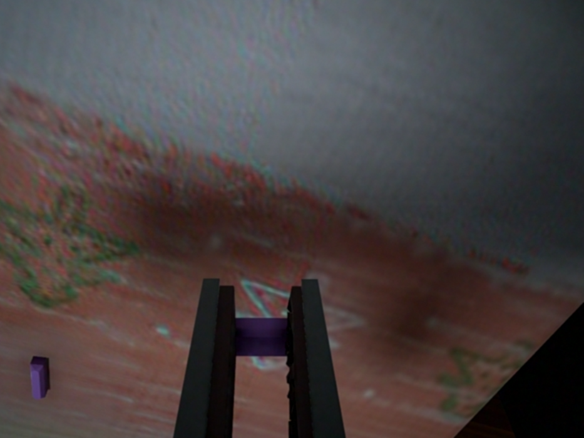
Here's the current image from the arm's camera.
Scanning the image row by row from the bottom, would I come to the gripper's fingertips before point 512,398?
No
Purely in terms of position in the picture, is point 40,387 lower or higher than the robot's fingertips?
Lower
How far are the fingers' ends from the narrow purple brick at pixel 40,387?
Around 98 mm
